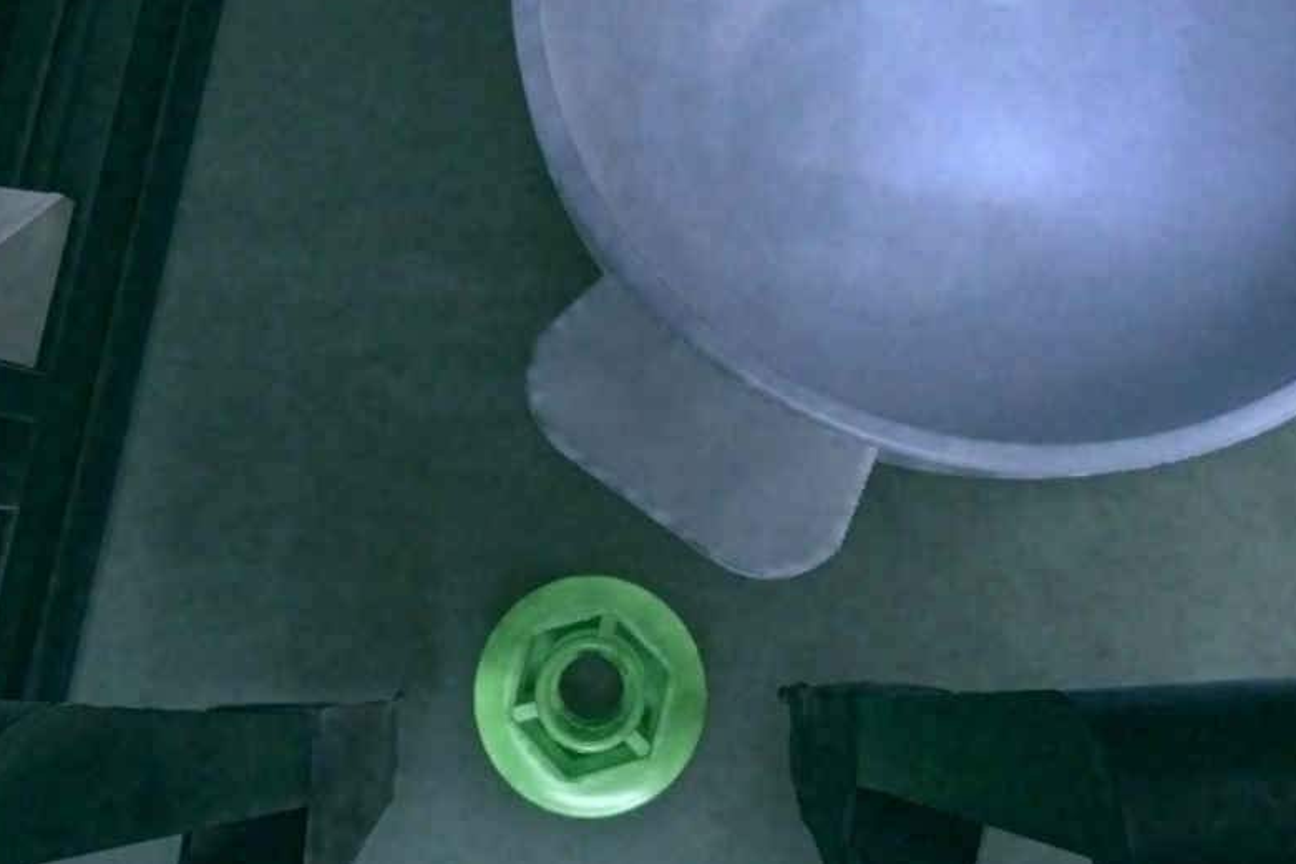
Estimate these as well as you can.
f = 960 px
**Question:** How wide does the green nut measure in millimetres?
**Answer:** 34 mm

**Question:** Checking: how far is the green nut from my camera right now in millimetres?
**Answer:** I'd estimate 140 mm.

